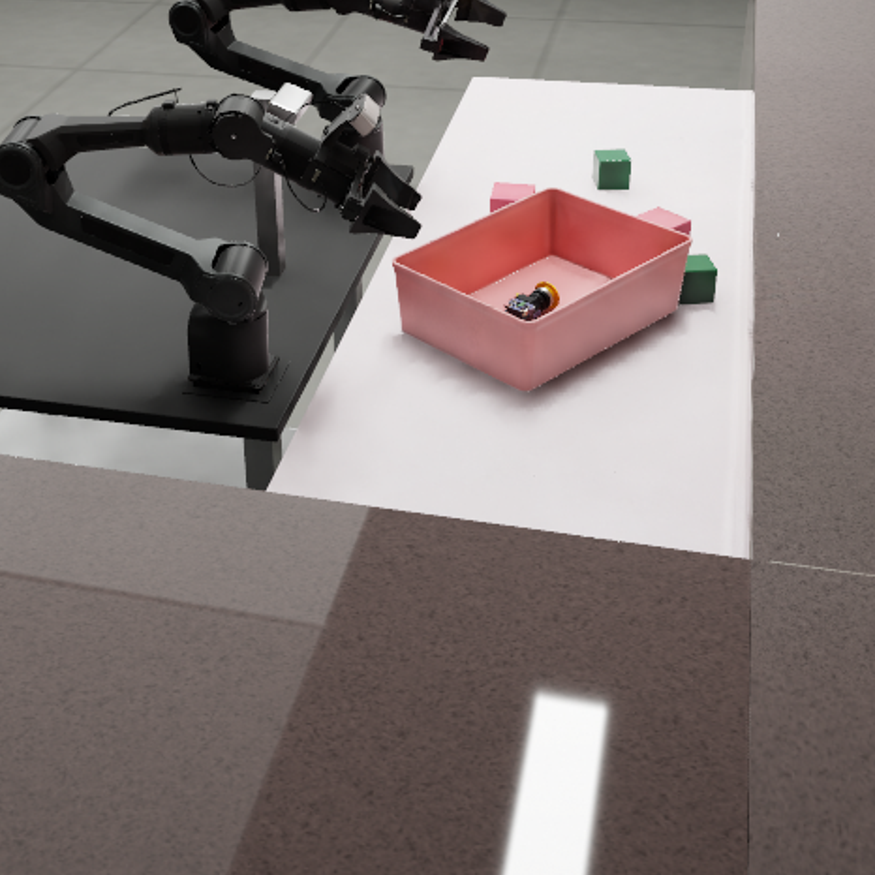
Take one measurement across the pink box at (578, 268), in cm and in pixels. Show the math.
Physical size ≈ 35.5 cm
Edge pixels: (422, 341), (668, 228)
Size in the image = √((668 - 422)² + (341 - 228)²) = 271 px
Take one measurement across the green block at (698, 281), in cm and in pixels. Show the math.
Physical size ≈ 6.7 cm
Edge pixels: (696, 303), (701, 253)
Size in the image = √((701 - 696)² + (303 - 253)²) = 50 px
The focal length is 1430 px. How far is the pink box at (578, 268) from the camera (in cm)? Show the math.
Distance from the camera = focal length · physical size / size in the image = 1430 · 35.5 / 271 = 187.3 cm
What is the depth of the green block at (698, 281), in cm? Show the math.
Distance from the camera = focal length · physical size / size in the image = 1430 · 6.7 / 50 = 191.6 cm
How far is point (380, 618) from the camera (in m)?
1.215
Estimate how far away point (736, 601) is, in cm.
121.6
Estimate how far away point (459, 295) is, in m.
1.713
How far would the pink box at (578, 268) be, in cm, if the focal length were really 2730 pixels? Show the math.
Distance from the camera = focal length · physical size / size in the image = 2730 · 35.5 / 271 = 357.6 cm
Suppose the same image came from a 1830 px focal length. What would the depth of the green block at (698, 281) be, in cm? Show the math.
Distance from the camera = focal length · physical size / size in the image = 1830 · 6.7 / 50 = 245.2 cm
